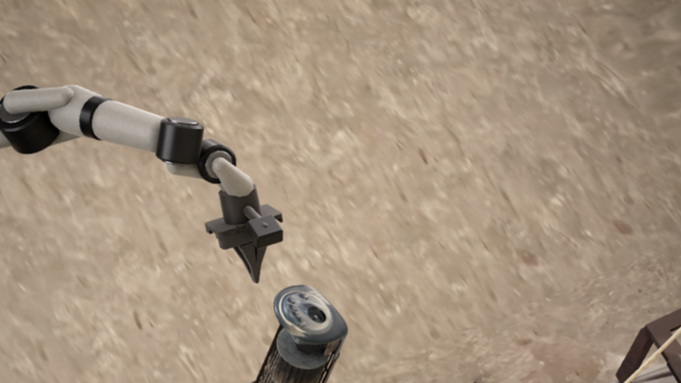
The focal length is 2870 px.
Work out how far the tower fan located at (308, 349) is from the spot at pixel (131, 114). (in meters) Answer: 0.49 m
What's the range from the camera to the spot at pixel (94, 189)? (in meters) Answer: 5.98 m
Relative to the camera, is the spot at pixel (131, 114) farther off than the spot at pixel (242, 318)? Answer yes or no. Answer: no
